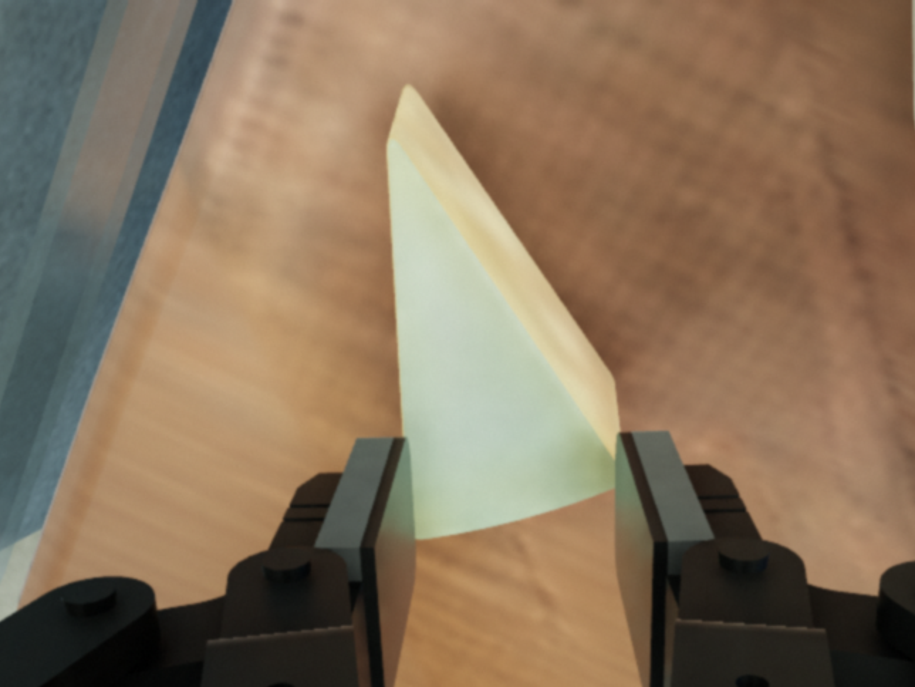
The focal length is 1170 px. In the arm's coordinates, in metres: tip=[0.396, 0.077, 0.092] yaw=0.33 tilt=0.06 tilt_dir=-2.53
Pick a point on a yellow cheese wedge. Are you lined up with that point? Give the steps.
Yellow cheese wedge: pixel (486, 450)
Going straight down, the gripper lands at: (519, 475)
Offset right in the picture ~ -0.005 m
Offset up in the picture ~ 0.005 m
Picture right, in the arm's axes = (cos(yaw), sin(yaw)) = (cos(0.33), sin(0.33)) = (0.946, 0.324)
Picture up, in the arm's axes = (-sin(yaw), cos(yaw)) = (-0.324, 0.946)
Move = offset right * picture right + offset up * picture up = -0.005 * (0.946, 0.324) + 0.005 * (-0.324, 0.946) = (-0.006, 0.003) m
Target = tip + move = (0.396, 0.077) + (-0.006, 0.003) = (0.390, 0.080) m
Distance to move = sqrt((-0.006)**2 + 0.003**2) = 0.007 m
Lined up (within 0.02 m)? 0.007 < 0.02, so yes
